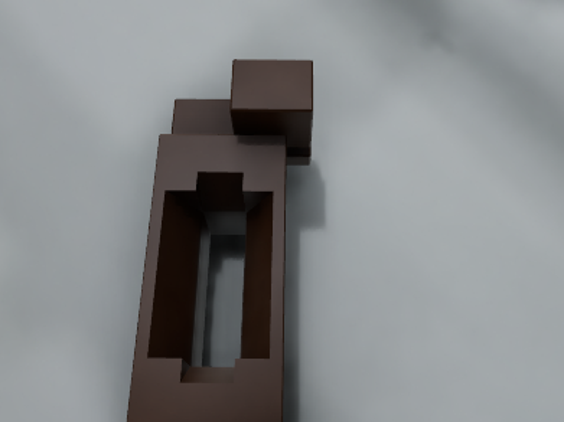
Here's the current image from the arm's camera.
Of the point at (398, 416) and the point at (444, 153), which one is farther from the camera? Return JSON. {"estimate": "point at (444, 153)"}
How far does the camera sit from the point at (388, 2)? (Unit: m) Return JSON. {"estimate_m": 0.172}
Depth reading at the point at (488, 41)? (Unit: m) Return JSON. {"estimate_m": 0.167}
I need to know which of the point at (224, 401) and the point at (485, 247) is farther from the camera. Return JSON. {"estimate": "point at (485, 247)"}
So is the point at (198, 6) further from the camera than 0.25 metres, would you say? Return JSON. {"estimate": false}
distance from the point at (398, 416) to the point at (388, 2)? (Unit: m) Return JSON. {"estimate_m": 0.106}
